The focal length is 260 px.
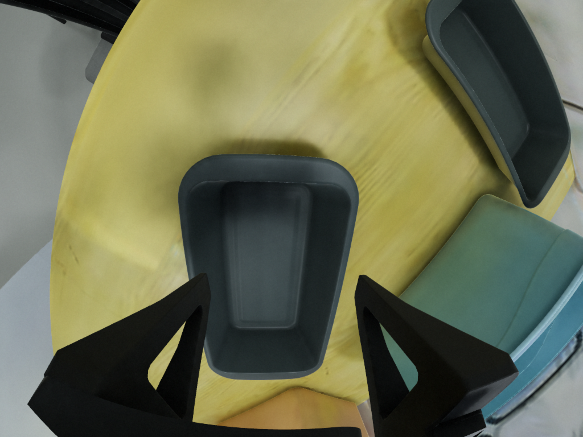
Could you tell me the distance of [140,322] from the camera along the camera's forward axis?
0.06 m

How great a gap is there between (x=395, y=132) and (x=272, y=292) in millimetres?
211

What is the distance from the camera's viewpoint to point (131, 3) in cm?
37.5

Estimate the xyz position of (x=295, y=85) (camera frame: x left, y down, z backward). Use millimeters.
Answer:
(-3, -111, -201)

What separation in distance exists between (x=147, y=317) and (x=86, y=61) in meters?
1.19

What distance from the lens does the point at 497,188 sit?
0.27 m

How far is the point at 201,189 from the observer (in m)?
0.19

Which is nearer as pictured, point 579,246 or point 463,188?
point 579,246

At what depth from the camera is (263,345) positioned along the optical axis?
0.29 meters

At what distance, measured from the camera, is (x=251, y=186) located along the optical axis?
23.3 cm

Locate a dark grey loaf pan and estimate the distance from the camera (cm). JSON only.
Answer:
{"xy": [479, 41], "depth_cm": 18.7}

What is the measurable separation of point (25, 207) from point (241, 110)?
152.9 centimetres

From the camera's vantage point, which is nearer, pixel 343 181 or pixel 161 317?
pixel 161 317

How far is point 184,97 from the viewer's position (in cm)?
19.4

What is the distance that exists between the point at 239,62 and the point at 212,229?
0.472 feet

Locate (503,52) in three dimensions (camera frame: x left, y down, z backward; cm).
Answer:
(-22.8, -17.9, -17.9)

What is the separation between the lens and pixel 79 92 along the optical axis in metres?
0.74

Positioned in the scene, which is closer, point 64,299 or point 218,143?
point 218,143
